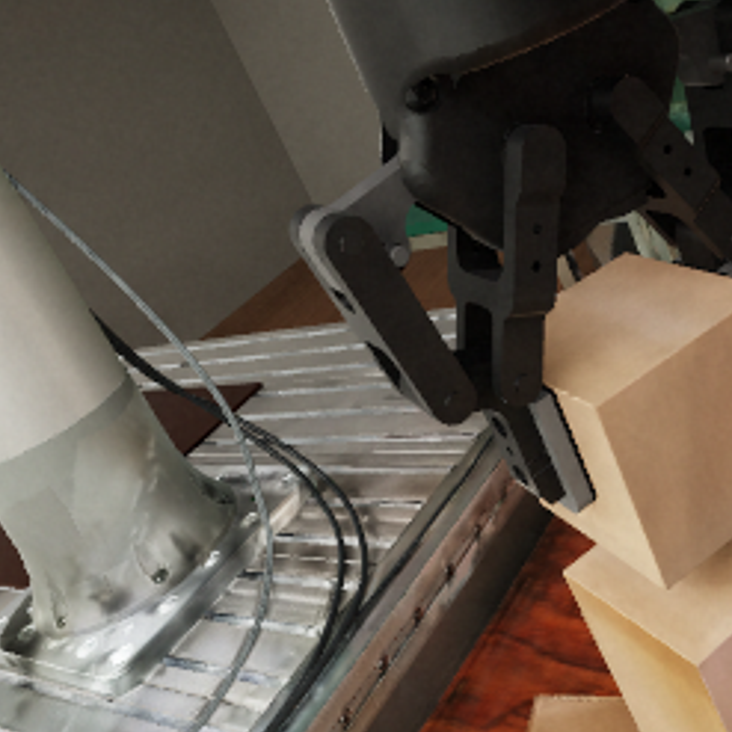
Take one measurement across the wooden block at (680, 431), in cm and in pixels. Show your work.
Actual size ≈ 8.4 cm
Opposite edges: (678, 583), (684, 267)
Size in pixels = √((684 - 678)² + (583 - 267)²) = 316 px
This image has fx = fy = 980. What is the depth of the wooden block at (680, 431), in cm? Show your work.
Distance from the camera = focal length · actual size / size in pixels = 980 · 8.4 / 316 = 26.1 cm
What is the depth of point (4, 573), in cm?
87.7
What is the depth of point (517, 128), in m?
0.23
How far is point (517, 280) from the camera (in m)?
0.23
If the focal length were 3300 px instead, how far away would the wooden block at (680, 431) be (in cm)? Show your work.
Distance from the camera = focal length · actual size / size in pixels = 3300 · 8.4 / 316 = 87.7 cm
